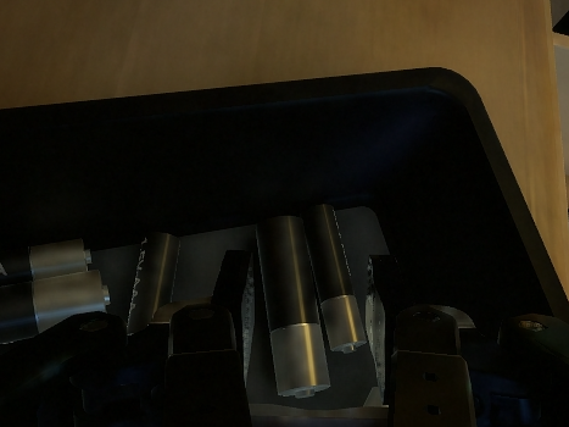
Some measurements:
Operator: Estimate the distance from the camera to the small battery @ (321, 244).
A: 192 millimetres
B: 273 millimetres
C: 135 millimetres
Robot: A
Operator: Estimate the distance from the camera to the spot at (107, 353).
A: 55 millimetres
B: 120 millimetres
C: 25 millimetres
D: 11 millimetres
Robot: B
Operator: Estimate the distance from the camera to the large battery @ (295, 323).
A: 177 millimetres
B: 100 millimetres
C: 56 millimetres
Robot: A
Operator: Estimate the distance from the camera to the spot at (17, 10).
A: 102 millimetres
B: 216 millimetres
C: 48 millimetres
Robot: B
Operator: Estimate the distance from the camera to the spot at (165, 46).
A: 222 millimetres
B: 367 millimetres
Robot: A
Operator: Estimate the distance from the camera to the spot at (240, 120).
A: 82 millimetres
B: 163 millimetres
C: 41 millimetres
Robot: B
